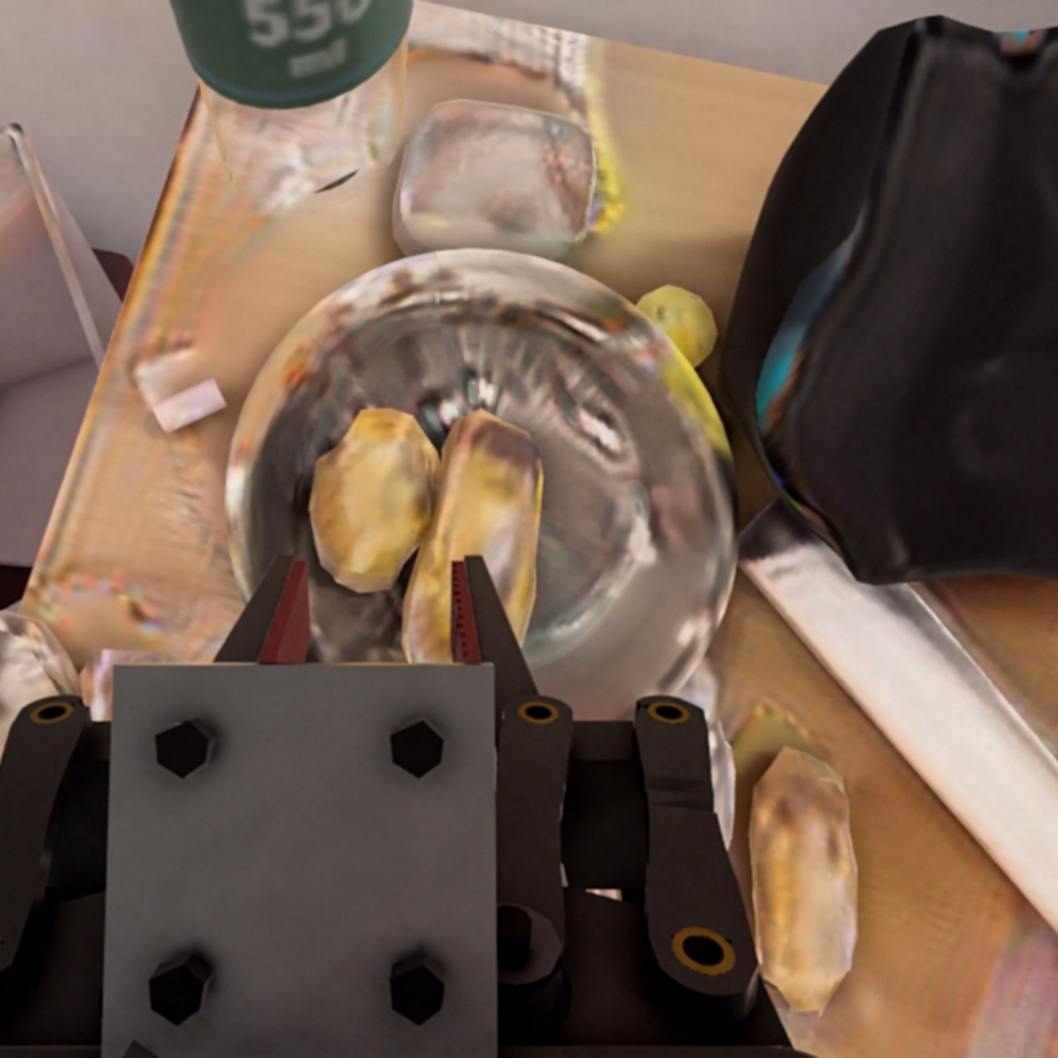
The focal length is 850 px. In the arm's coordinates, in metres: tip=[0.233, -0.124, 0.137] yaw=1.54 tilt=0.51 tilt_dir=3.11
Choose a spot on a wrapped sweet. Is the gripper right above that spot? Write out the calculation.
Wrapped sweet: pixel (788, 856)
Spot straight below the gripper: (385, 617)
Error right in the picture ≈ 0.113 m
Error up in the picture ≈ -0.067 m
Picture right, in the arm's axes = (cos(yaw), sin(yaw)) = (cos(1.54), sin(1.54)) = (0.031, 1.000)
Picture up, in the arm's axes = (-sin(yaw), cos(yaw)) = (-1.000, 0.031)
Move = error right · picture right + error up · picture up = 0.113 · (0.031, 1.000) + (-0.067) · (-1.000, 0.031) = (0.071, 0.111) m
New position = tip + move = (0.233, -0.124) + (0.071, 0.111) = (0.304, -0.013) m
Length of the move = √(0.071² + 0.111²) = 0.132 m
Lined up (within 0.02 m)? 0.132 ≥ 0.02, so no
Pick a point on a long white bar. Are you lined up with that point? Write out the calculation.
Long white bar: pixel (992, 751)
Spot straight below the gripper: (385, 617)
Error right in the picture ≈ 0.170 m
Error up in the picture ≈ -0.038 m
Picture right, in the arm's axes = (cos(yaw), sin(yaw)) = (cos(1.54), sin(1.54)) = (0.031, 1.000)
Picture up, in the arm's axes = (-sin(yaw), cos(yaw)) = (-1.000, 0.031)
Move = error right · picture right + error up · picture up = 0.170 · (0.031, 1.000) + (-0.038) · (-1.000, 0.031) = (0.043, 0.169) m
New position = tip + move = (0.233, -0.124) + (0.043, 0.169) = (0.276, 0.045) m
Length of the move = √(0.043² + 0.169²) = 0.174 m
Lined up (within 0.02 m)? 0.174 ≥ 0.02, so no
